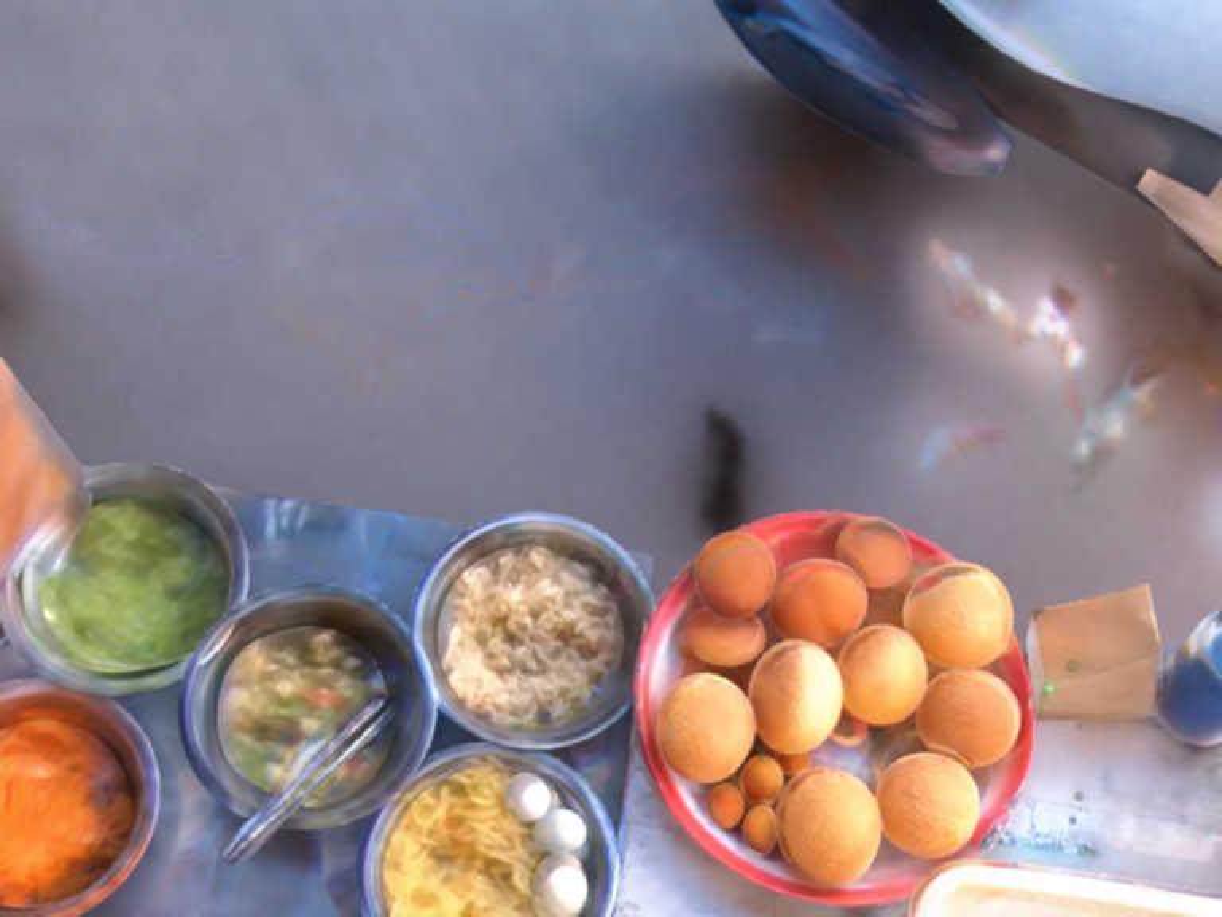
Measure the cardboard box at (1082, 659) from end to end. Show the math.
Actual span ≈ 12.2 cm
Opposite edges: (1029, 667), (1161, 648)
Apparent span = √((1161 - 1029)² + (667 - 648)²) = 133 px
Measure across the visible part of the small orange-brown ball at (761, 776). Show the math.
Actual span ≈ 4.5 cm
Opposite edges: (761, 754), (761, 805)
Apparent span = 805 - 754 = 51 px
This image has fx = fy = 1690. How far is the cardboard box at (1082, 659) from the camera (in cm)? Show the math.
Distance = focal length × actual span / apparent span = 1690 × 12.2 / 133 = 155.0 cm
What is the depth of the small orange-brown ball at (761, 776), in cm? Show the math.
Distance = focal length × actual span / apparent span = 1690 × 4.5 / 51 = 149.1 cm
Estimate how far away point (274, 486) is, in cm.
247.9
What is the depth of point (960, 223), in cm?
278.3
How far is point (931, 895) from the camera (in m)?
1.392
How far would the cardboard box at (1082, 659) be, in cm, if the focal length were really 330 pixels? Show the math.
Distance = focal length × actual span / apparent span = 330 × 12.2 / 133 = 30.3 cm
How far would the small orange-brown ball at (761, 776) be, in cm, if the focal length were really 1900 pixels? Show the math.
Distance = focal length × actual span / apparent span = 1900 × 4.5 / 51 = 167.6 cm
